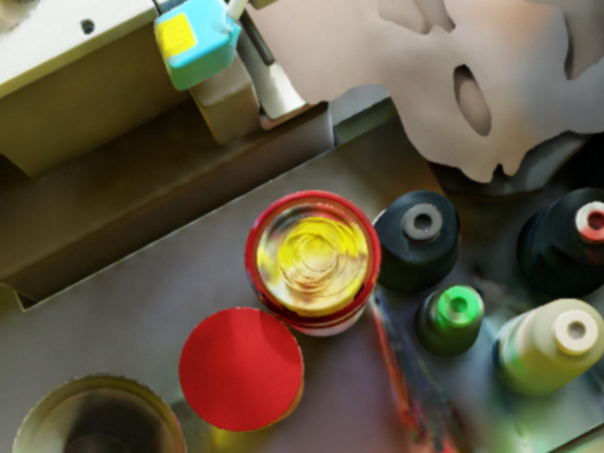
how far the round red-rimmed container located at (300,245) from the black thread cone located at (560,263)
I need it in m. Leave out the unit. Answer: 0.154
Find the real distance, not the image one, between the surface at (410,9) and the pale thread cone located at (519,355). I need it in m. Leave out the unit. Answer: 0.210
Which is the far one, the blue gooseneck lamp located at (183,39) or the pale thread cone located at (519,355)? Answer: pale thread cone
